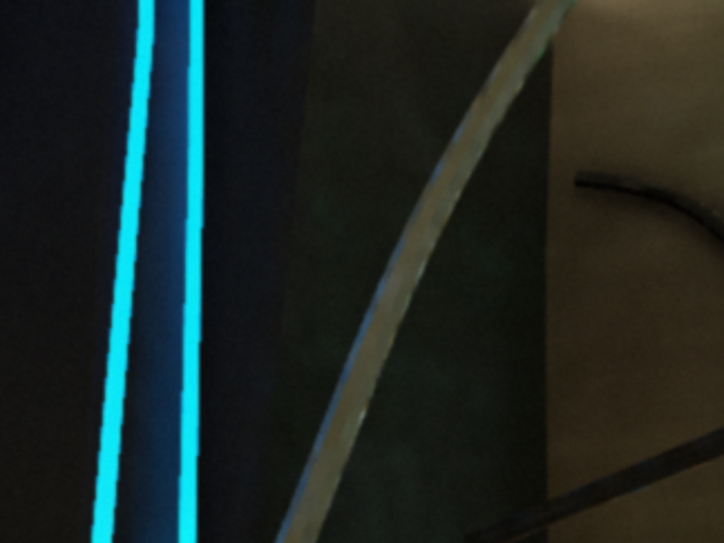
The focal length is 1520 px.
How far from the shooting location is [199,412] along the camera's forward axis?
0.319 meters

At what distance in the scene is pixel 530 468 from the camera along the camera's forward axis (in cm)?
51.1

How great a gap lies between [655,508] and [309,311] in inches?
7.17

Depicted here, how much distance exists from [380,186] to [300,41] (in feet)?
0.230

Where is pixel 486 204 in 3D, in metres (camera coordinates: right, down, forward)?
(0.042, -0.023, 0.518)

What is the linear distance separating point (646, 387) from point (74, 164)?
26.4 cm

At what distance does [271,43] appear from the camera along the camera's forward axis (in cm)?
37.7

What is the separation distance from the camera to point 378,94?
44.4 centimetres

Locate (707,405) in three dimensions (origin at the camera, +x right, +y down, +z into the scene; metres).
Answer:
(0.116, 0.045, 0.514)

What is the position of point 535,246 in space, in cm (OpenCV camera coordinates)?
(6.4, -0.9, 56.2)

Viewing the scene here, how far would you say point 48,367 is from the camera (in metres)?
0.299

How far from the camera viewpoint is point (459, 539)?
0.439m

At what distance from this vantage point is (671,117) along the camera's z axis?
0.581 m

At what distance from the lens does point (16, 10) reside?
0.365 m

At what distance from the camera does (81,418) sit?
28.8cm

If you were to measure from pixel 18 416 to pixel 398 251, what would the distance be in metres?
0.082
